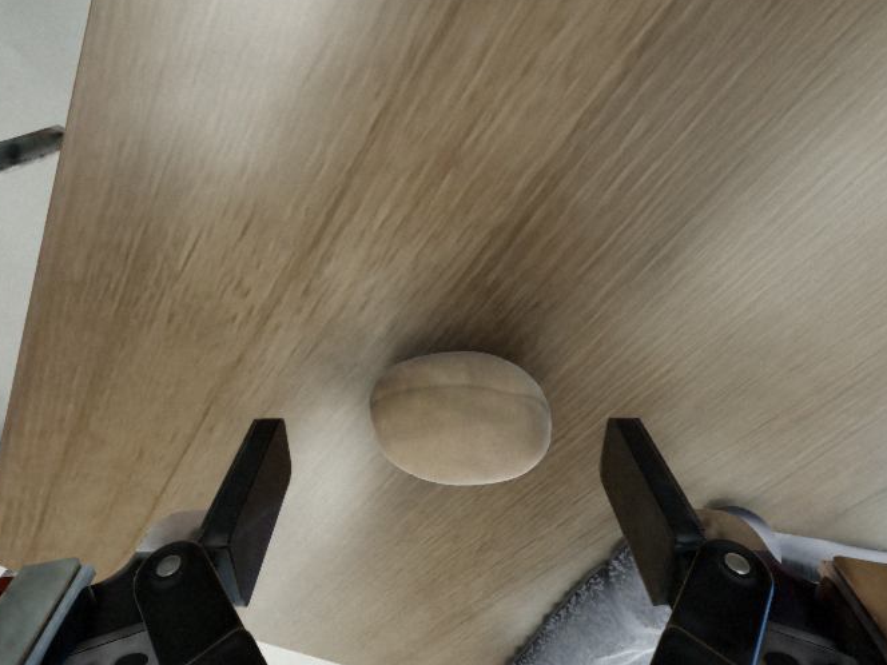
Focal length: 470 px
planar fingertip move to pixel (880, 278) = Right: 5in, then up: 2in.
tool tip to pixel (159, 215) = 4in.
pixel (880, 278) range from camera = 5in.
